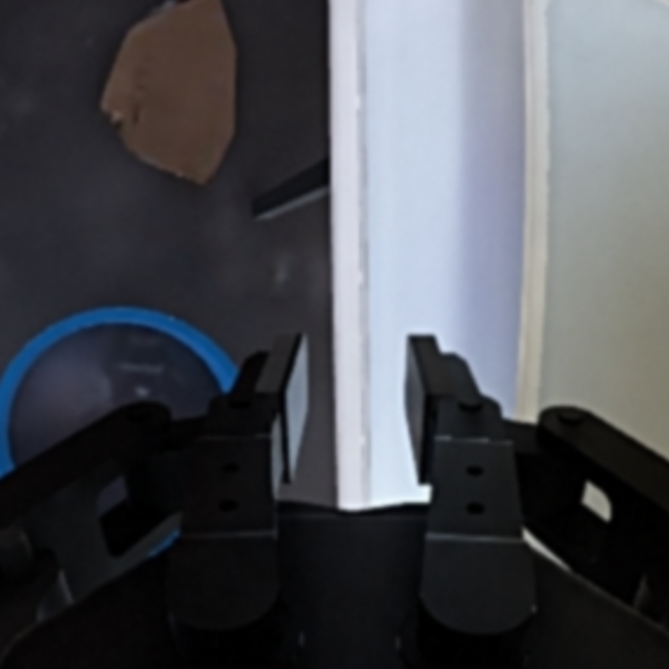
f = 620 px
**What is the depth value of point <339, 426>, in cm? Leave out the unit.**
20.7

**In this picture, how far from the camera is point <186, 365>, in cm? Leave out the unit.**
72.7

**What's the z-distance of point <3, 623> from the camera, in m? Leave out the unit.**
0.069

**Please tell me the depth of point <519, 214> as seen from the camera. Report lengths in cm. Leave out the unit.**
24.9

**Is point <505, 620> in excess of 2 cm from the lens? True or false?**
True

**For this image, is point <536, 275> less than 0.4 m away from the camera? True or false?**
True

